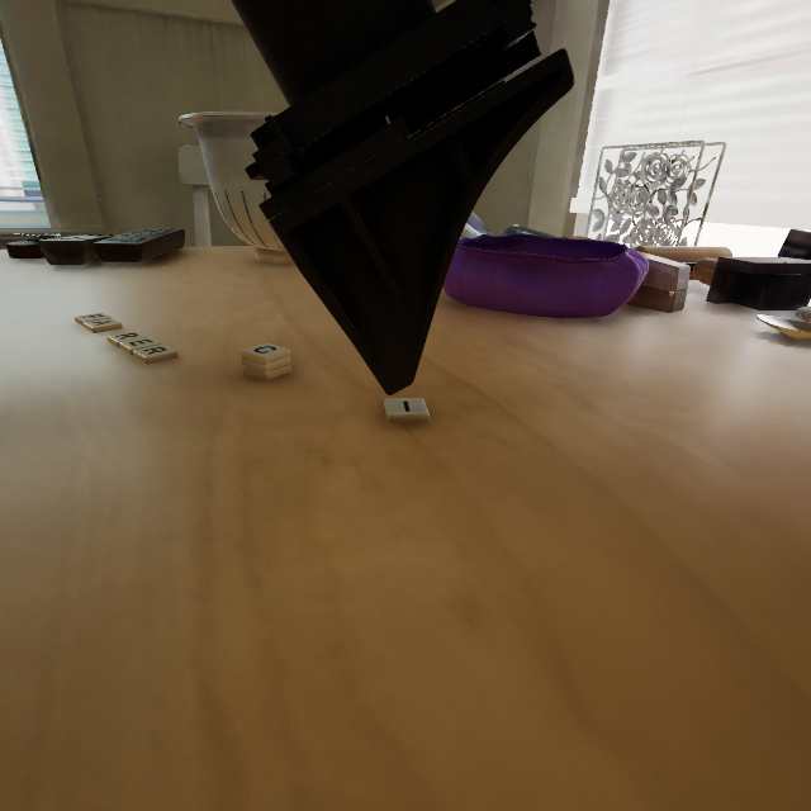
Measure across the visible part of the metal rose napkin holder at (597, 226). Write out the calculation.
True size ≈ 15.7 cm
Opposite edges: (595, 180), (710, 201)
Size in pixels = sqrt((710 - 595)^2 + (201 - 180)^2) = 117 px
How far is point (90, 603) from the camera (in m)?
0.116
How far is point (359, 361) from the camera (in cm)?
28.1
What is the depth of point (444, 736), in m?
0.090
